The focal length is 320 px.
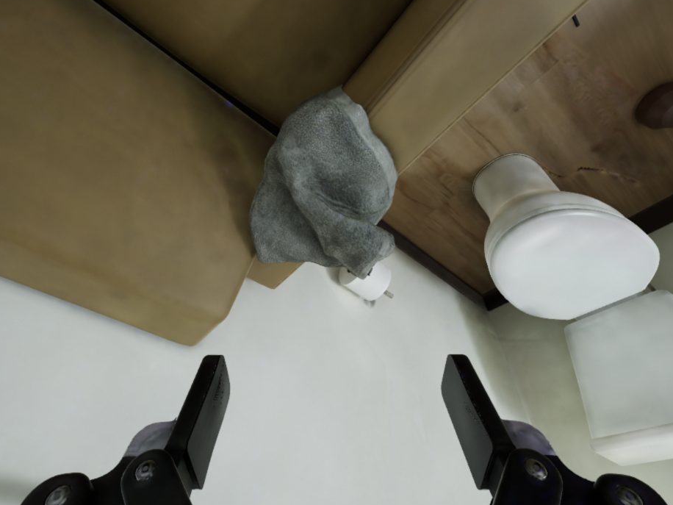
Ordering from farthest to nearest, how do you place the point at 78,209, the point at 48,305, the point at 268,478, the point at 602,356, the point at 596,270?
the point at 602,356, the point at 596,270, the point at 268,478, the point at 48,305, the point at 78,209

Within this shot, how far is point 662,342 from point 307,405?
1.051 meters

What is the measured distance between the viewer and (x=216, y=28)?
572 mm

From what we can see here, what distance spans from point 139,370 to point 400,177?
1.076 m

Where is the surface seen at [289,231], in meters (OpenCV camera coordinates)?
(-0.076, -0.035, 0.511)

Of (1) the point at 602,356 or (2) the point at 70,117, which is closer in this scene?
(2) the point at 70,117

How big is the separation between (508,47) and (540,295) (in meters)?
0.872

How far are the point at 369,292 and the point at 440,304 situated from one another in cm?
56.0

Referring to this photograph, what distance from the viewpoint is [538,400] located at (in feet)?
4.301

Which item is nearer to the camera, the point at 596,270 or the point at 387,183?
the point at 387,183

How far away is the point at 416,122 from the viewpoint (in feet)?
1.413

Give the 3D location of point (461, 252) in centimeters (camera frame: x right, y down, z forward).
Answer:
(58.6, -0.2, 153.8)

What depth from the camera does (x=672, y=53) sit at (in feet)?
3.195

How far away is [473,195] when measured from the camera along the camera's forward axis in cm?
132.0

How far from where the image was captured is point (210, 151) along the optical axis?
545 millimetres

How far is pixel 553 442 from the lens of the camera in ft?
3.970

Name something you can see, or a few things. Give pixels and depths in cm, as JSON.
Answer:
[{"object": "plunger", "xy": [665, 108], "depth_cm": 100.3}, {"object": "grey towel", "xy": [327, 220], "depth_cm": 43.3}]

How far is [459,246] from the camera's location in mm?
1513
